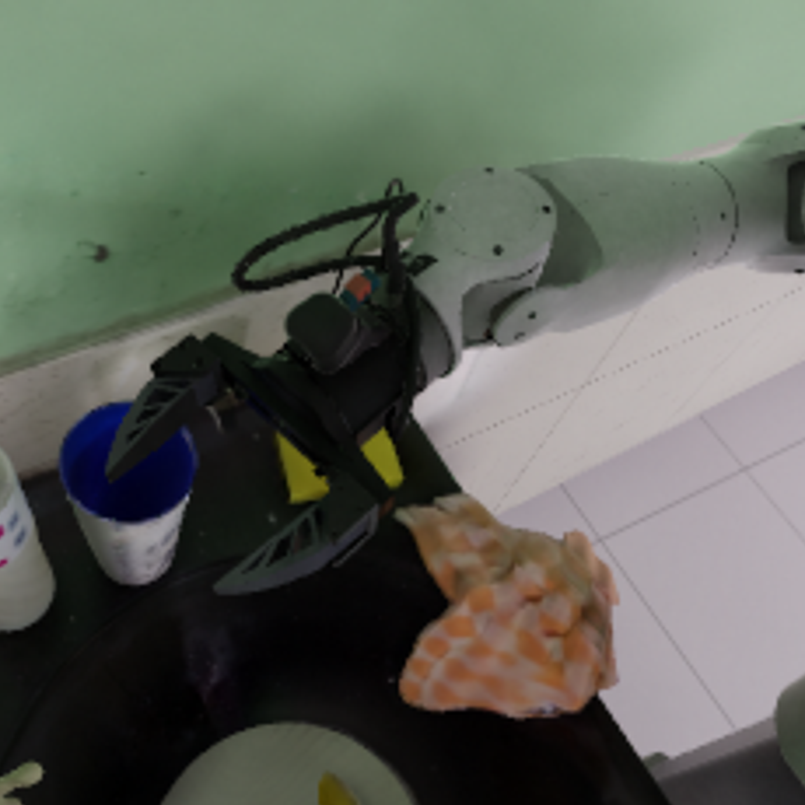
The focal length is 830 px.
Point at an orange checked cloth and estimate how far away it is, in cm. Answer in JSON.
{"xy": [519, 596], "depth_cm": 70.2}
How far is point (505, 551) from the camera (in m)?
0.722
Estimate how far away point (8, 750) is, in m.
0.604
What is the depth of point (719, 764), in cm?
65.2
